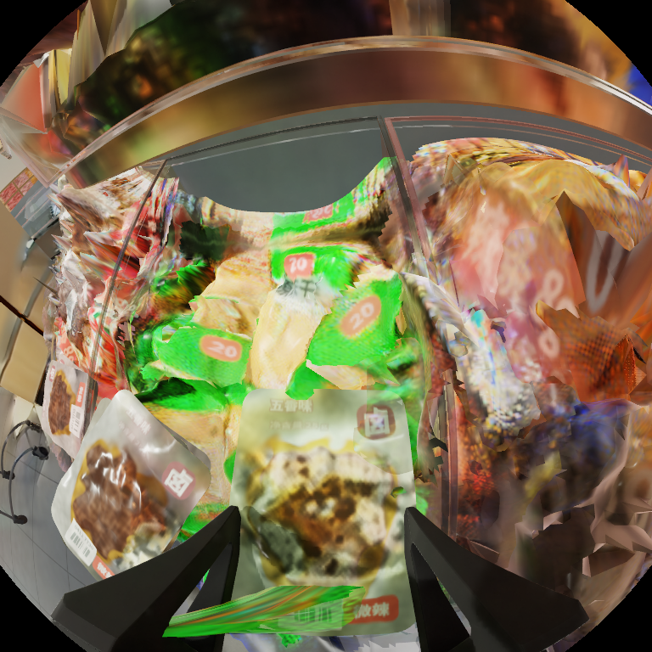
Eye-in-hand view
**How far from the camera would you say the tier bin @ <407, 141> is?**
~119 mm

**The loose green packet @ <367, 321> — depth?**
~130 mm

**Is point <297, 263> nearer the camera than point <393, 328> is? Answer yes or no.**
no

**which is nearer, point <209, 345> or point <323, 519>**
point <323, 519>

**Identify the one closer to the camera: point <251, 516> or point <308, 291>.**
point <251, 516>

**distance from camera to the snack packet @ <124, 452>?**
~107 mm

